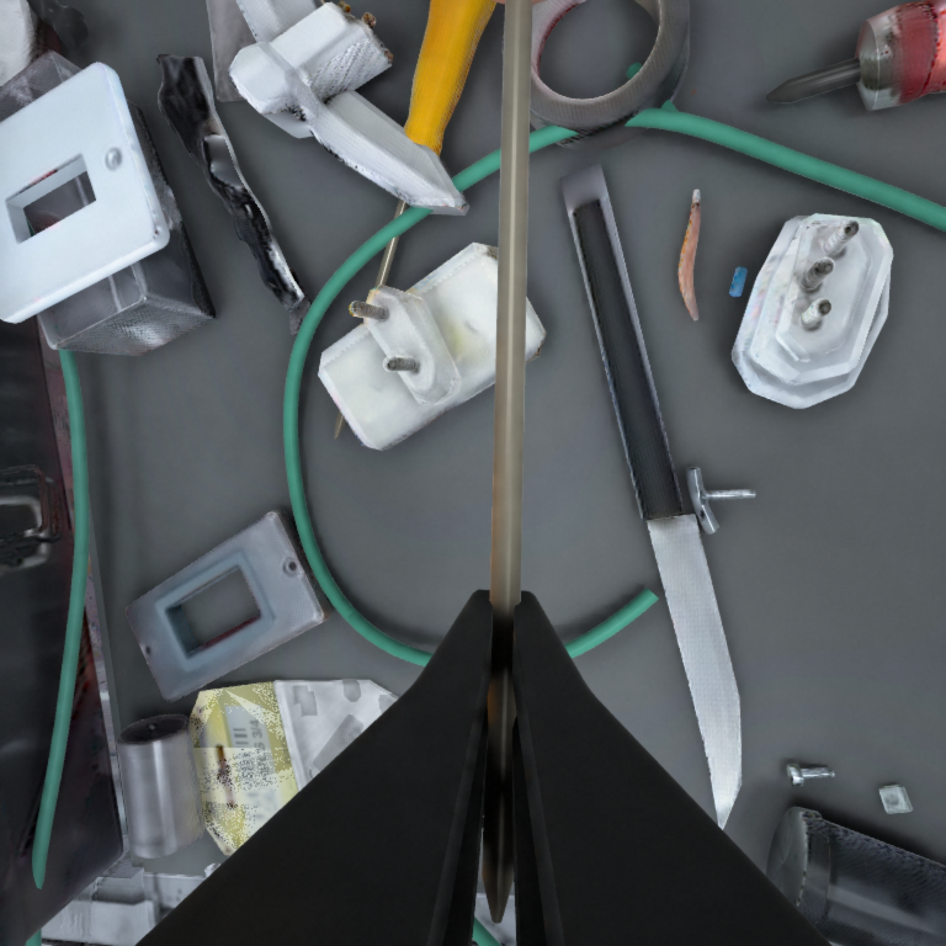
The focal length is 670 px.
To be in line with the red stubby screwdriver near (x=886, y=49), the fingertips should slide 0.099 m right.
Measured against the claw, the white switch cover plate near (x=44, y=274) lies left.
For pointing at the white switch cover plate near (x=44, y=274), the required shift in the wrist image is up.
The end effector points straight at the yellow handled screwdriver near (x=450, y=40) after shifting 0.022 m left and 0.089 m up.
Counting only the direction the gripper points, the cream plug adapter near (x=434, y=324) is ahead of the jaw tips by 0.129 m.
The sideways correction needed to align the end effector with the silver cylinder near (x=161, y=823) is 0.133 m left.
The gripper's remaining advance to be level with the red stubby screwdriver near (x=886, y=49) is 0.135 m.
